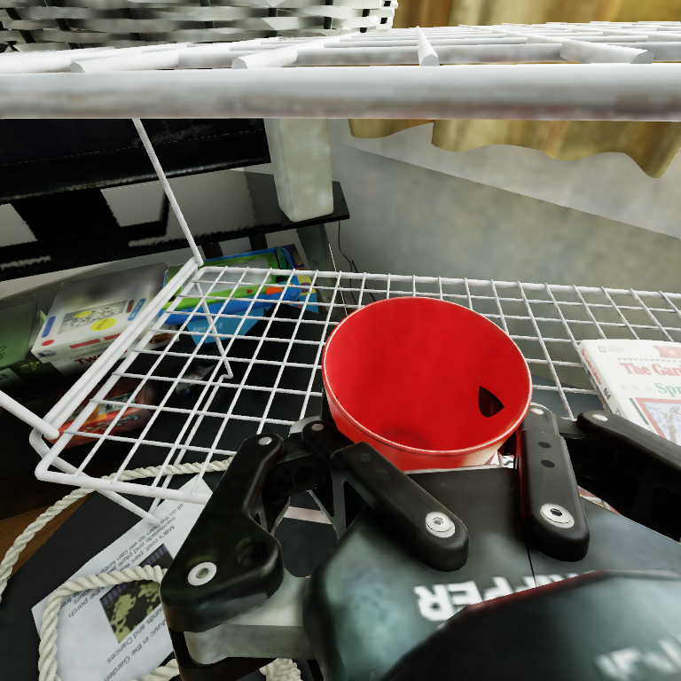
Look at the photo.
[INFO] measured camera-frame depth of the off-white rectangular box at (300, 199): 65.0 cm
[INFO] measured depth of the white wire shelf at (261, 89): 4.7 cm
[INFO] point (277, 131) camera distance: 56.4 cm
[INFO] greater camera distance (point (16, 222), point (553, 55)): point (16, 222)
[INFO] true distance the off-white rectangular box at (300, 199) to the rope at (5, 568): 66.1 cm
